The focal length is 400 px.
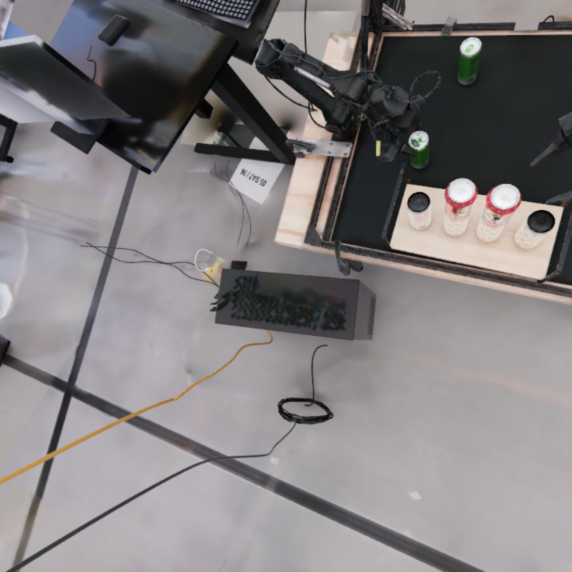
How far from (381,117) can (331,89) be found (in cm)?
14.7

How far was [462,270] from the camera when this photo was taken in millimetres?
1116

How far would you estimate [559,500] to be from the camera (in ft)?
5.42

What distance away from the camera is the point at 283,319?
1.59 meters

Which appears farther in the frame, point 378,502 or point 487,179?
point 378,502

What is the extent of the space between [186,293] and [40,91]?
1353mm

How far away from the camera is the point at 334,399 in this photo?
203.3cm

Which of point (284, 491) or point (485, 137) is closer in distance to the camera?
point (485, 137)

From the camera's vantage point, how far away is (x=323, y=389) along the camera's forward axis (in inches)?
81.07

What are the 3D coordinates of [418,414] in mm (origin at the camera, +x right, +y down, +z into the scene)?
(631, 610, 1885)

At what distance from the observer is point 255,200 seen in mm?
2357

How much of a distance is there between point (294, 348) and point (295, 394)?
24.2 cm

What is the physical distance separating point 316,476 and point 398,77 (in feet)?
5.92

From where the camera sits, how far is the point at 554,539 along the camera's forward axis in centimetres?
164.1

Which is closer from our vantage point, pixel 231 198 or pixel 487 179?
pixel 487 179

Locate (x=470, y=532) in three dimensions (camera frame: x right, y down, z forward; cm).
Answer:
(81.1, 108.3, 174.7)

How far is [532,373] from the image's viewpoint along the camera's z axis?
5.739ft
